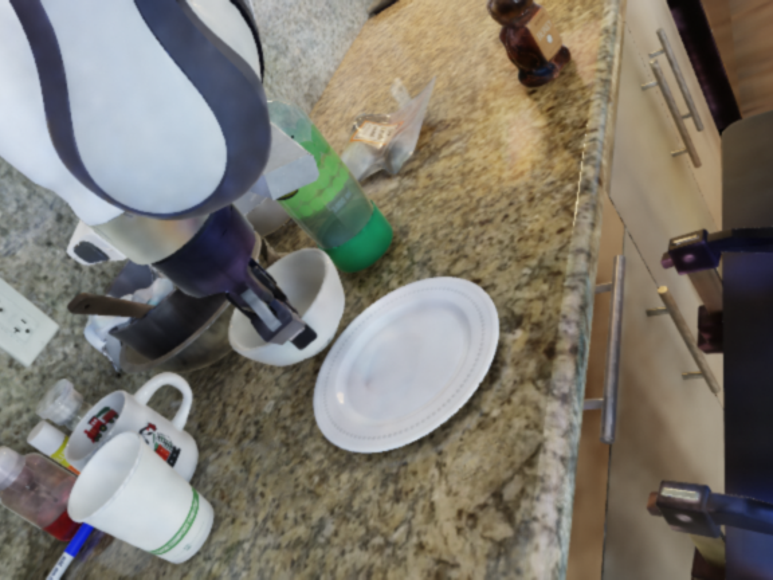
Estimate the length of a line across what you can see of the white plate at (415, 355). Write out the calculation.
Physical span ≈ 18.7 cm
Opposite edges: (330, 440), (482, 288)
Apparent span = √((482 − 330)² + (440 − 288)²) = 215 px
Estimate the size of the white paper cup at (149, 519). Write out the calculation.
Physical span ≈ 12.9 cm
Opposite edges: (89, 460), (188, 558)
Apparent span = √((188 − 89)² + (558 − 460)²) = 139 px
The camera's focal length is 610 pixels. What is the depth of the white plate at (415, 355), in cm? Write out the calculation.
Depth = focal length × physical span ÷ apparent span = 610 × 18.7 ÷ 215 = 53.1 cm
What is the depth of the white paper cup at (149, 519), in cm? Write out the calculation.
Depth = focal length × physical span ÷ apparent span = 610 × 12.9 ÷ 139 = 56.6 cm
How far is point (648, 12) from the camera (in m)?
1.084
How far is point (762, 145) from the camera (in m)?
0.520
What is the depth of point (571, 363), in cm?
44.4
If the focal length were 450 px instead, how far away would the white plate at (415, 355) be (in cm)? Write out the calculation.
Depth = focal length × physical span ÷ apparent span = 450 × 18.7 ÷ 215 = 39.1 cm
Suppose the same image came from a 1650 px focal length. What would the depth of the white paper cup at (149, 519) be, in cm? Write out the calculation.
Depth = focal length × physical span ÷ apparent span = 1650 × 12.9 ÷ 139 = 153.1 cm
